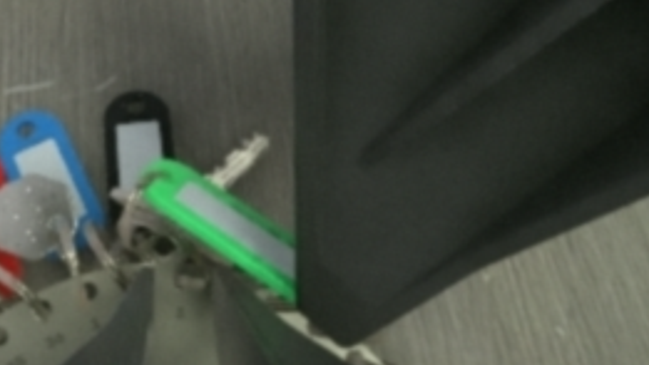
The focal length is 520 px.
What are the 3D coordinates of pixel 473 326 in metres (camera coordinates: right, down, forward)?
(0.037, 0.040, 0.182)

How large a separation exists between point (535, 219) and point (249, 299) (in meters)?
0.046

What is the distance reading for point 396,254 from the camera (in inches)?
3.78

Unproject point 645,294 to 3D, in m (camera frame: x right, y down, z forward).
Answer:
(0.088, 0.031, 0.204)

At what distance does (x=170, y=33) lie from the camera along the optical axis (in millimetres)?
175

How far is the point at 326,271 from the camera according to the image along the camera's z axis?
0.320ft

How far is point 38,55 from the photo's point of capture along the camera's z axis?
15.7 cm

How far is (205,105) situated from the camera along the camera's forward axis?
0.173 meters

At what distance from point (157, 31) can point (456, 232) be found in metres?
0.127

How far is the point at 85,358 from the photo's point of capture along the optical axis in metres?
0.066

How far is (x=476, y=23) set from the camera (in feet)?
0.268

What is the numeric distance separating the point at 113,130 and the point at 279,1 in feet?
0.268

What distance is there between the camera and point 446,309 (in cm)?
18.1
